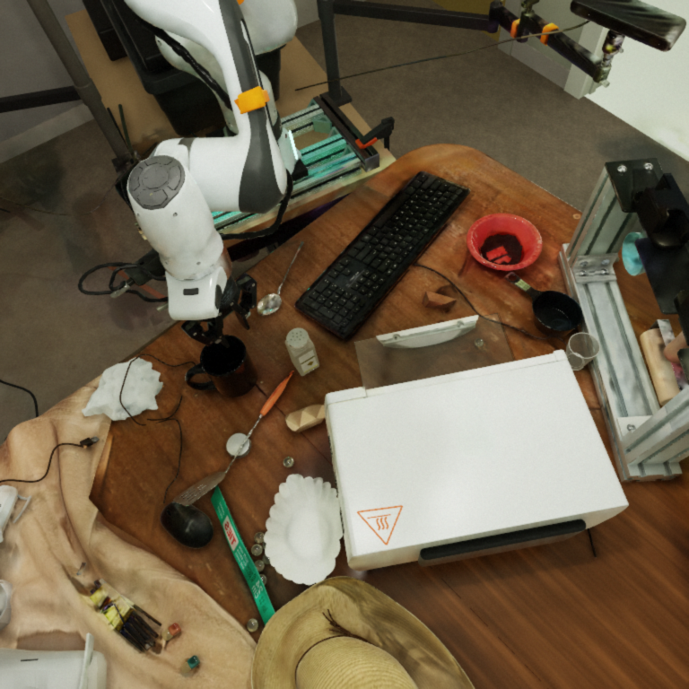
**Question:** Not the pixel distance, the real one: how far is the black keyboard near (401, 238) from the black measuring cup near (548, 315)? Use m. Format: JSON
**Answer:** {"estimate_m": 0.336}

**Question:** distance from camera to the small clear cup near (579, 343)? Use m. Format: JSON
**Answer:** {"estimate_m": 0.941}

**Question:** Measure the white toaster oven near (461, 426) to the small clear cup near (579, 343), straight line. Use m. Format: JSON
**Answer:** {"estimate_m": 0.372}

**Question:** I want to know how far the white fluted container near (307, 549) is from pixel (562, 152). Use m. Format: JSON
**Answer:** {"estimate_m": 2.107}

